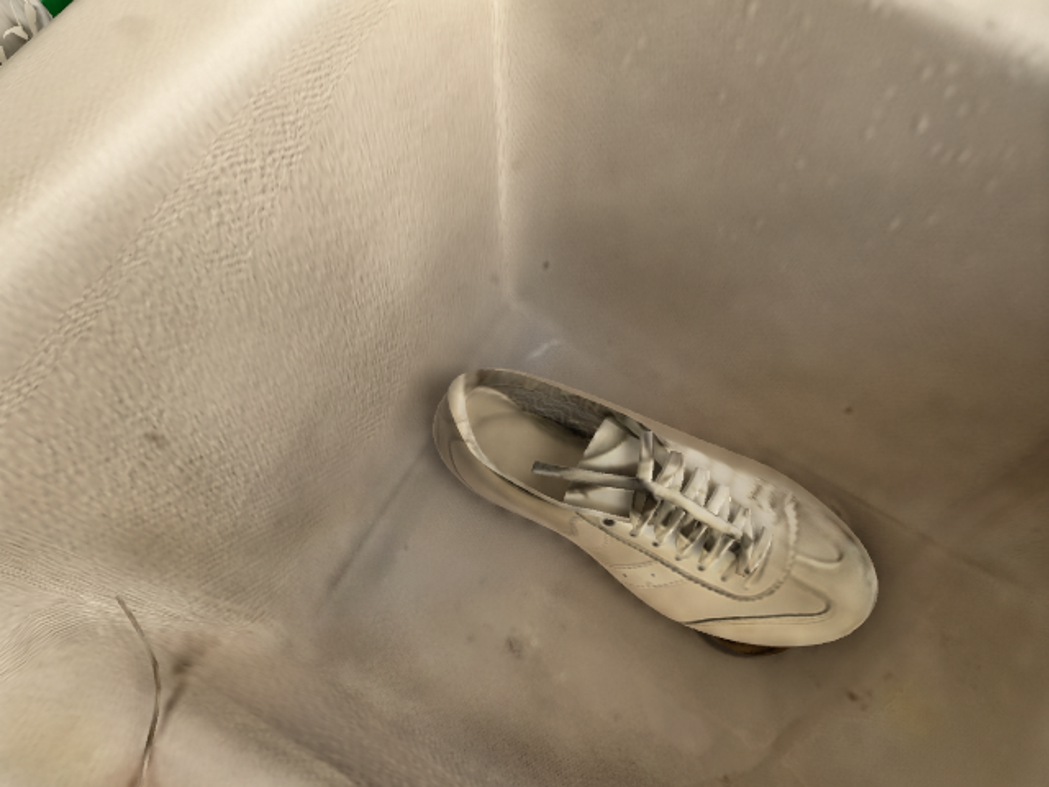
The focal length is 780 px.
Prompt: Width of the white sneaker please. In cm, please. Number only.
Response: 8.3

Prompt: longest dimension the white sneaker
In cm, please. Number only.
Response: 24.0

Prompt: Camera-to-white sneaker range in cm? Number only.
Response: 38.9

